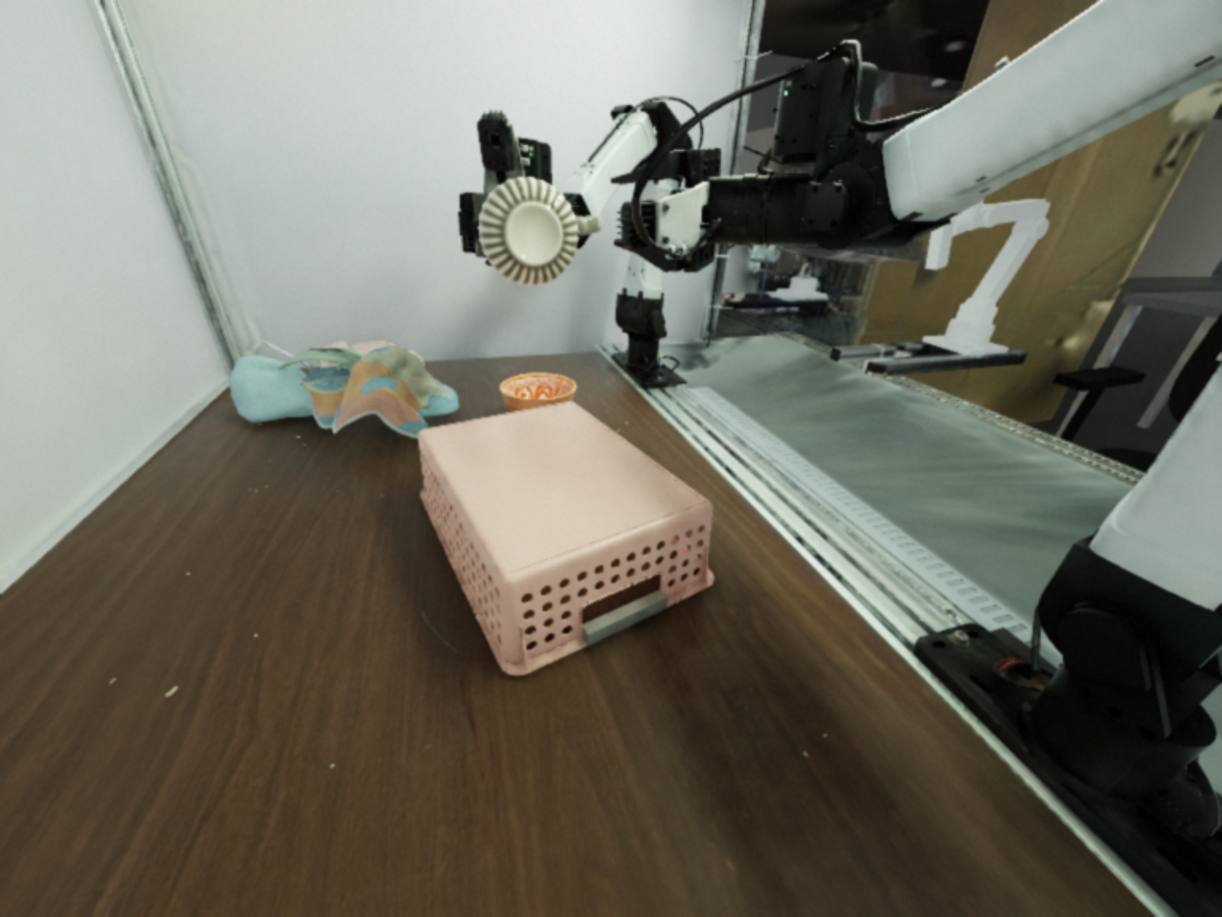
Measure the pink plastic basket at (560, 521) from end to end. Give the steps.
Real span ≈ 21.9 cm
Endpoints: (450, 562), (660, 466)
Apparent span = sqrt((660 - 450)^2 + (562 - 466)^2) = 231 px
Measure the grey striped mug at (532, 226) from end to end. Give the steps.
Real span ≈ 9.8 cm
Endpoints: (495, 269), (561, 193)
Apparent span = sqrt((561 - 495)^2 + (269 - 193)^2) = 101 px
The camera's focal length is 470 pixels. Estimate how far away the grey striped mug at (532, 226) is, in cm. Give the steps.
Distance = focal length * real span / apparent span = 470 * 9.8 / 101 = 45.6 cm
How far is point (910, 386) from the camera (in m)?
0.949
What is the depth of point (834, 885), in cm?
24.7
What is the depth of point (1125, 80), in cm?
21.9
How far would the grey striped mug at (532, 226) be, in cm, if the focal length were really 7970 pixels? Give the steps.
Distance = focal length * real span / apparent span = 7970 * 9.8 / 101 = 773.3 cm
